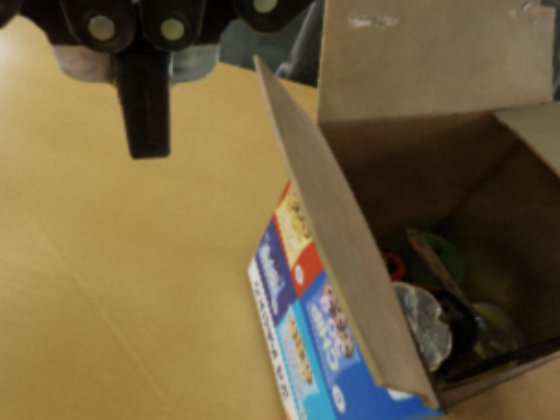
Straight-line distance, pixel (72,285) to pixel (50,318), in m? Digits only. 0.038
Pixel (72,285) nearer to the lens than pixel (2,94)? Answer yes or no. yes
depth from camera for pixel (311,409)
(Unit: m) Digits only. 0.282
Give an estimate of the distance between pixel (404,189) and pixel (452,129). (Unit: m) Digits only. 0.077
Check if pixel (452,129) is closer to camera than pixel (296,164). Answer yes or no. no
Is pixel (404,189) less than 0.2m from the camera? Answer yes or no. no
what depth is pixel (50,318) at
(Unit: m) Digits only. 0.342
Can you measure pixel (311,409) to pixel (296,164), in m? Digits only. 0.216
